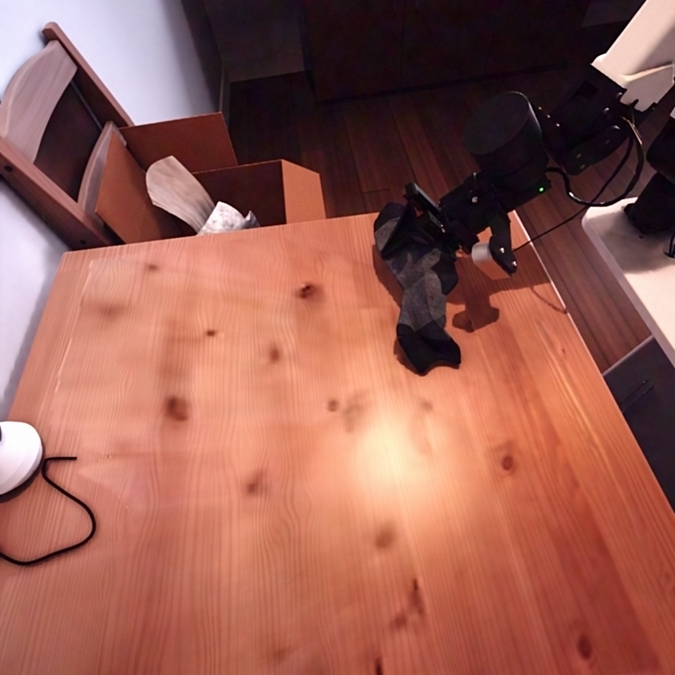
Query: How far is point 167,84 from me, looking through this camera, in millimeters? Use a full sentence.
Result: The camera sees point 167,84 at a depth of 1298 millimeters.
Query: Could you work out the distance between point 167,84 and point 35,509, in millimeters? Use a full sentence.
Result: Going straight from point 167,84 to point 35,509 covers 1407 millimeters.
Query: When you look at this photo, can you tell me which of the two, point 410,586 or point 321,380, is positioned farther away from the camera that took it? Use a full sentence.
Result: Of point 410,586 and point 321,380, the camera is farther from point 321,380.
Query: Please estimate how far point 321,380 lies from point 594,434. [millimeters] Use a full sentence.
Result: The distance separating point 321,380 and point 594,434 is roughly 313 millimeters.
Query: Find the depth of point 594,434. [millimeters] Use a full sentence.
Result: The distance between the camera and point 594,434 comes out to 411 millimeters.
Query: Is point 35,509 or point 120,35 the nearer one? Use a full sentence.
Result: Of point 35,509 and point 120,35, nearest the camera position is point 35,509.
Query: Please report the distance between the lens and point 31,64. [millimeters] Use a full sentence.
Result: Relative to the camera, point 31,64 sits at a depth of 630 millimeters.
